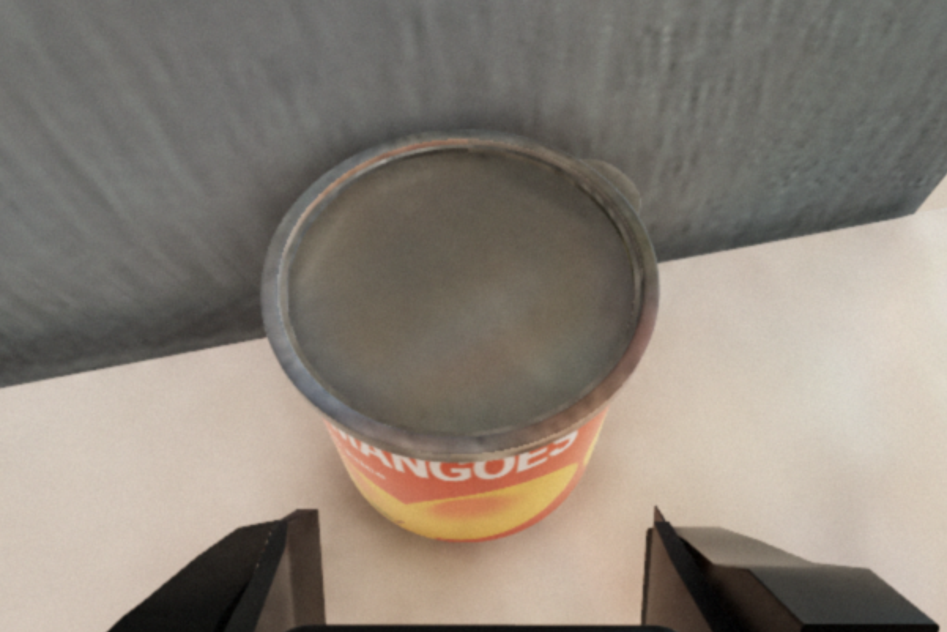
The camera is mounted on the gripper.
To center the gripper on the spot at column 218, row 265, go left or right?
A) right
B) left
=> B
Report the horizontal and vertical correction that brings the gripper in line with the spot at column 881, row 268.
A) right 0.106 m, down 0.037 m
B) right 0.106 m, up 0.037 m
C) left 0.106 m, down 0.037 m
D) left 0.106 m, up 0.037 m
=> B
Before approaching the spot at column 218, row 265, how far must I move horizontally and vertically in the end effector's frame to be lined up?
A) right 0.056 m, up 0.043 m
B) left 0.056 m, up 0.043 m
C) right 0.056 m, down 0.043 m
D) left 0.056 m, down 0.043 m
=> B
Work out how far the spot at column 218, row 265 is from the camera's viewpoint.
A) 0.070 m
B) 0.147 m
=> B
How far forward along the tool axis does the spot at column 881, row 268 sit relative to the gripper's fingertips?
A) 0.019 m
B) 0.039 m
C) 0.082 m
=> C
